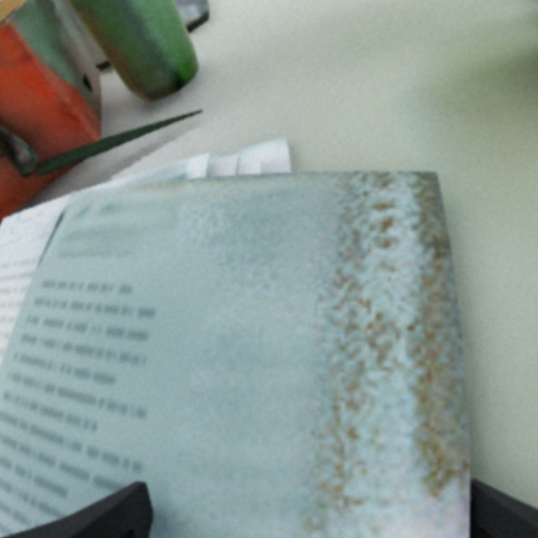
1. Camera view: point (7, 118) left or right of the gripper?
Left
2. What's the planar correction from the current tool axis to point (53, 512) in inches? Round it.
4 inches to the left, 1 inch down
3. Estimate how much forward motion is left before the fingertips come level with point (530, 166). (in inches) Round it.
~3 inches
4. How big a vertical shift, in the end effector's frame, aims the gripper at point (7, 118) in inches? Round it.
6 inches up
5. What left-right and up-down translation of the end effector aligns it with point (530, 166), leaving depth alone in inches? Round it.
4 inches to the right, 4 inches up
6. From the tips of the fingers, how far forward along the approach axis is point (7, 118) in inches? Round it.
~6 inches
